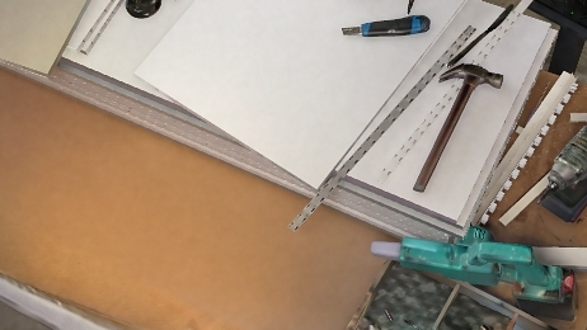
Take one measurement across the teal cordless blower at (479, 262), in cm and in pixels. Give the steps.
True size: about 11.3 cm
Edge pixels: (471, 284), (491, 232)
Apparent size = sqrt((491 - 471)^2 + (284 - 232)^2) = 56 px
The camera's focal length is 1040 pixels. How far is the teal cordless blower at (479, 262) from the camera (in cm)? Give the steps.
Distance = focal length * true size / apparent size = 1040 * 11.3 / 56 = 209.9 cm
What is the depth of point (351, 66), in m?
2.210
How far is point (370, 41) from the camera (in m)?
2.230
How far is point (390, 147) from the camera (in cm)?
213.0
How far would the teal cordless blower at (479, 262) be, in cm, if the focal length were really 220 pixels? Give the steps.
Distance = focal length * true size / apparent size = 220 * 11.3 / 56 = 44.4 cm
